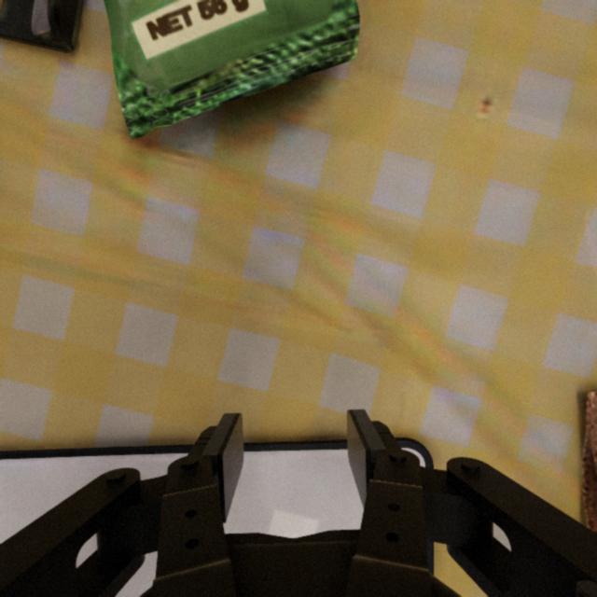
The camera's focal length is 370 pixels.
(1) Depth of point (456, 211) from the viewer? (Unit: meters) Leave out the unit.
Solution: 0.182
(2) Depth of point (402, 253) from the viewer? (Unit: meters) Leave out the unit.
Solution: 0.183
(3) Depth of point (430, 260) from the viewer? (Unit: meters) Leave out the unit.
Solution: 0.183
